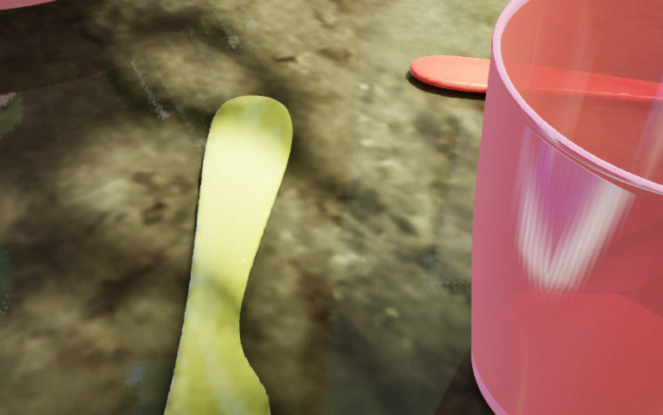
1. Of the two, the coral knife at (470,68) and the yellow-green utensil at (236,181), which is closest to the camera?
The yellow-green utensil
2. Please tell me the depth of pixel (457,313) as seen from the camera. Report lengths in cm. No need to be exact.
25 cm
3. Depth to pixel (318,228), please. Report lengths in cm. No need to be exact.
27 cm
4. Which object lies further away from the lens, pixel (430,398) or pixel (398,96)?
Pixel (398,96)
5. camera to pixel (390,109) distance pls
Report lengths in cm. No need to be exact.
31 cm
6. Hey, which is nearer the camera, pixel (405,82) or pixel (359,367)?
Pixel (359,367)
7. Distance, the yellow-green utensil at (236,181) to the coral knife at (470,68) (cm)? No need to be exact.
9 cm
